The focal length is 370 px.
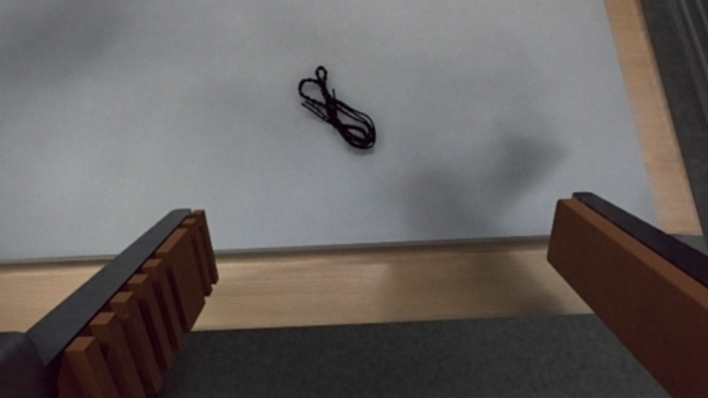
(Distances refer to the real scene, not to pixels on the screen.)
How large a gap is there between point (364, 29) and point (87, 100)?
0.21 meters

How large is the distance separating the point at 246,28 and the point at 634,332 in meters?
0.30

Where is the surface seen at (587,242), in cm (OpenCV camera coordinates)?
(4.0, 0.7, 6.4)

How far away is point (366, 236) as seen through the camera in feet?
0.79

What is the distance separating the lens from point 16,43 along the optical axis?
0.931 feet

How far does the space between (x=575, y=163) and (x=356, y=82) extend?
0.16 m

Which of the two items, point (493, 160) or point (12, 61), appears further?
point (12, 61)

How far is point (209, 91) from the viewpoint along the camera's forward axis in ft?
0.89

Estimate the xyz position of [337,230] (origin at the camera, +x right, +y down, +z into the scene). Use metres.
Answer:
(-0.011, 0.021, 0.243)

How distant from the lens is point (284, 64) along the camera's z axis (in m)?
0.28

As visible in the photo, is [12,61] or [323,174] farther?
[12,61]

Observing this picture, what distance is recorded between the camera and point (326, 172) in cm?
25.3

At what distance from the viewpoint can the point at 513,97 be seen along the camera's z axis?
0.26m

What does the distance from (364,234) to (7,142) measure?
262mm

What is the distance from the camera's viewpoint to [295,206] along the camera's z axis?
0.25 metres

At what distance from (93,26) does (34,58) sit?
0.05m

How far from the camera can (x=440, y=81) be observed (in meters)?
0.27

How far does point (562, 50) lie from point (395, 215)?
174 mm

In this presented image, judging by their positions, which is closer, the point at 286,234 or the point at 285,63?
the point at 286,234

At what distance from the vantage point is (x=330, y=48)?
0.28 metres

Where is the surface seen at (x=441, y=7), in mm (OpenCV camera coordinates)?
(66, -145, 284)
